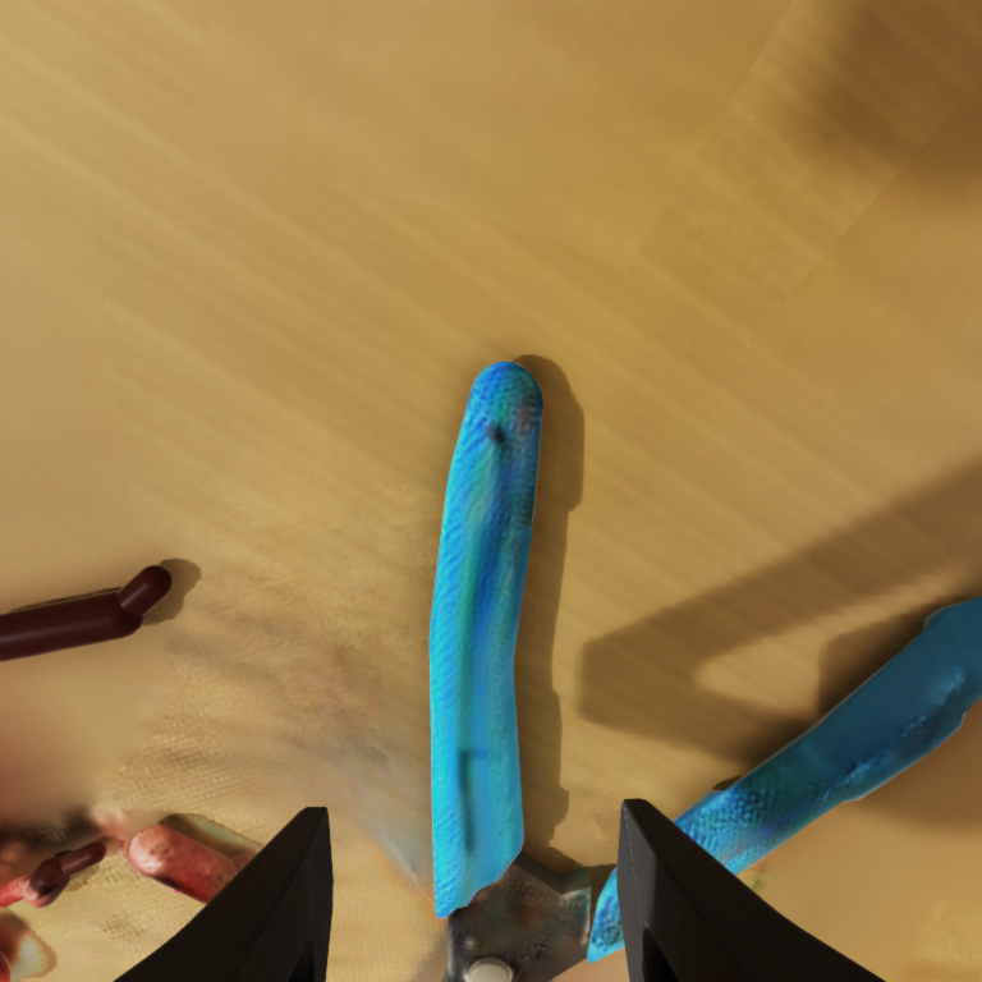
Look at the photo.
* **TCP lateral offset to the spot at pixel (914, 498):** Right: 68 millimeters
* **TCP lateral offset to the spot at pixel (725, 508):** Right: 39 millimeters
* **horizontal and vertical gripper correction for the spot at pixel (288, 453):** Left: 26 millimeters and up: 41 millimeters
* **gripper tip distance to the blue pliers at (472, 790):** 27 millimeters
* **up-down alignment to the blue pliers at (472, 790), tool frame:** Down: 12 millimeters
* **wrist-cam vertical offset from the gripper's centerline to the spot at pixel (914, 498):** Up: 33 millimeters
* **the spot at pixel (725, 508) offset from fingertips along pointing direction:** 33 millimeters
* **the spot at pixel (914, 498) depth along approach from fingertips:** 33 millimeters
